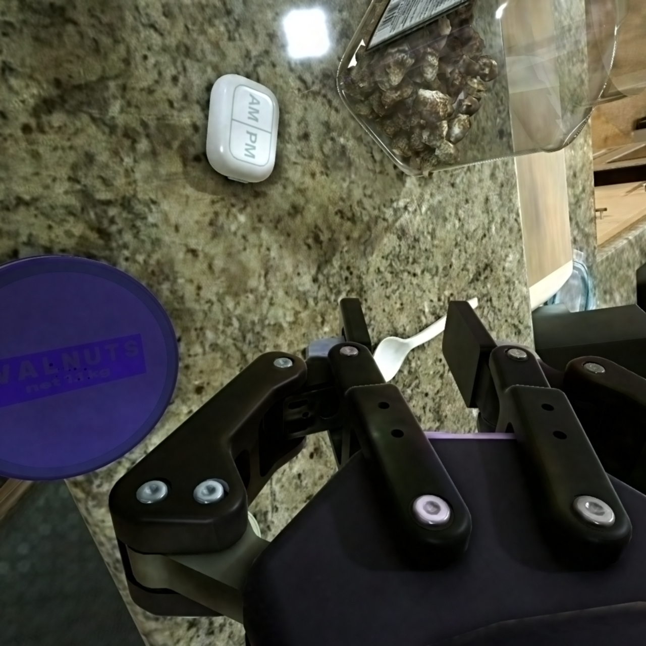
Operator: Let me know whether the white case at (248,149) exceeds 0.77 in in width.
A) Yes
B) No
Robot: A) Yes
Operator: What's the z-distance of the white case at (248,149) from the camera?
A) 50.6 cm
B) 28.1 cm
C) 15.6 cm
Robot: B) 28.1 cm
